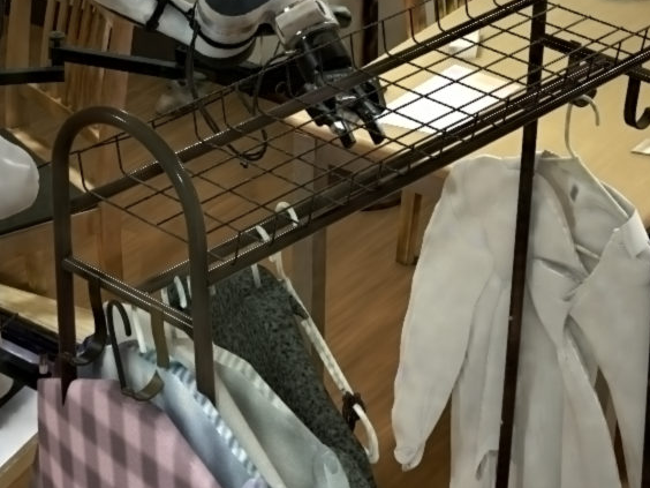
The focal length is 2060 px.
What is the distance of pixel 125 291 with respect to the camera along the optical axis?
2.149 meters

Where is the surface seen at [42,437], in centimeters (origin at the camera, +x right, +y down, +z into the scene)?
(-32.9, 22.5, 239.8)

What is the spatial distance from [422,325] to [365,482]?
0.938 m

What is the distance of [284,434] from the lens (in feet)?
7.080

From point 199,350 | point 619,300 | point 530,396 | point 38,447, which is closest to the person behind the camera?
point 199,350

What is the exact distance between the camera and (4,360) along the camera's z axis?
8.689 feet

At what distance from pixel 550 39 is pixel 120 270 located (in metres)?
1.942

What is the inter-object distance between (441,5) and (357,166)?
0.953m

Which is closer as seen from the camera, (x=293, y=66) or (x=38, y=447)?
(x=38, y=447)

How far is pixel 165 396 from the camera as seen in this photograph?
2159 mm

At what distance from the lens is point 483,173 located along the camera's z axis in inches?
116.17

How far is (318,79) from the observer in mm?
2931

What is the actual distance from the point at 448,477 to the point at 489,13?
185.5 cm

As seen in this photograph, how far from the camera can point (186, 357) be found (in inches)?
88.55

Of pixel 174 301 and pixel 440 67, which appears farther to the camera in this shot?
pixel 440 67

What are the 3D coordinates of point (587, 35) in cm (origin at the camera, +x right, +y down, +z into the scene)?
(55.8, -44.4, 439.7)

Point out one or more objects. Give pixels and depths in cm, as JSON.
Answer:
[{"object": "clothes rack", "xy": [575, 90], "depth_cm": 245.0}]

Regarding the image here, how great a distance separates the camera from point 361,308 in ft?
16.082
